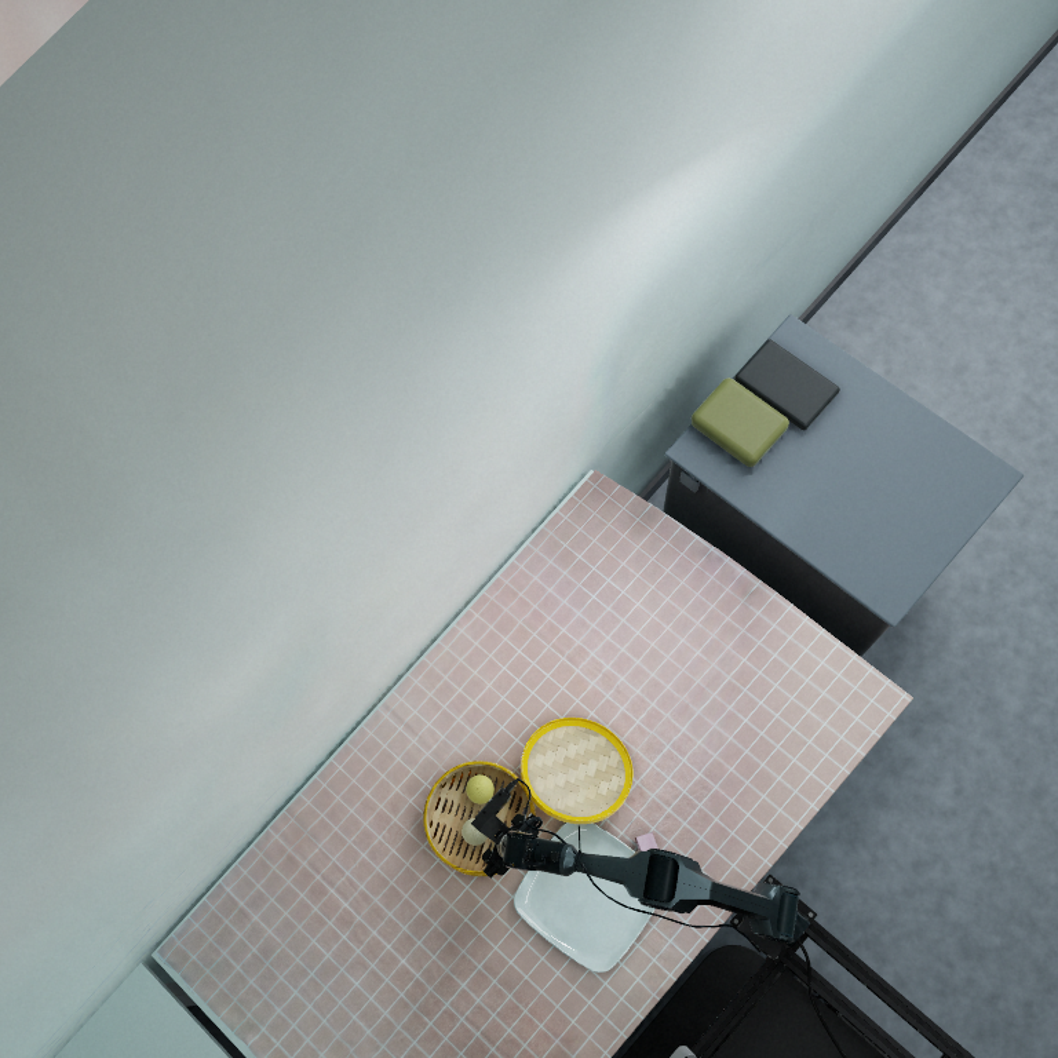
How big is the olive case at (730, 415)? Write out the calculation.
Actual size ≈ 16.9 cm
Edge pixels: (707, 398), (772, 446)
Size in pixels = √((772 − 707)² + (446 − 398)²) = 81 px
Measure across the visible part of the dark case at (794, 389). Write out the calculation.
Actual size ≈ 19.1 cm
Edge pixels: (751, 356), (822, 410)
Size in pixels = √((822 − 751)² + (410 − 356)²) = 89 px
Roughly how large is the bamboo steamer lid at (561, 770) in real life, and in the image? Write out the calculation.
Actual size ≈ 22.5 cm
Edge pixels: (521, 770), (633, 770)
Size in pixels = 633 − 521 = 112 px
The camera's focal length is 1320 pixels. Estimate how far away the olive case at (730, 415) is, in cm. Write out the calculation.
Depth = focal length × actual size ÷ size in pixels = 1320 × 16.9 ÷ 81 = 275.4 cm
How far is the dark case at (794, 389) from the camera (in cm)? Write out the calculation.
Depth = focal length × actual size ÷ size in pixels = 1320 × 19.1 ÷ 89 = 283.3 cm
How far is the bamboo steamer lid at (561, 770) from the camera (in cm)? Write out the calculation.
Depth = focal length × actual size ÷ size in pixels = 1320 × 22.5 ÷ 112 = 265.2 cm
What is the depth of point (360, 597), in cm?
224.3
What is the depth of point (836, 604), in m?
2.83
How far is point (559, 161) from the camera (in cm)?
169.2
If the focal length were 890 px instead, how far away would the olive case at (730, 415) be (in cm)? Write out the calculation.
Depth = focal length × actual size ÷ size in pixels = 890 × 16.9 ÷ 81 = 185.7 cm
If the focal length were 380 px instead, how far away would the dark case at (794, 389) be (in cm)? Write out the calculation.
Depth = focal length × actual size ÷ size in pixels = 380 × 19.1 ÷ 89 = 81.6 cm
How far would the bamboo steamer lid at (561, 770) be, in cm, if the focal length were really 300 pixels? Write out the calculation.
Depth = focal length × actual size ÷ size in pixels = 300 × 22.5 ÷ 112 = 60.3 cm
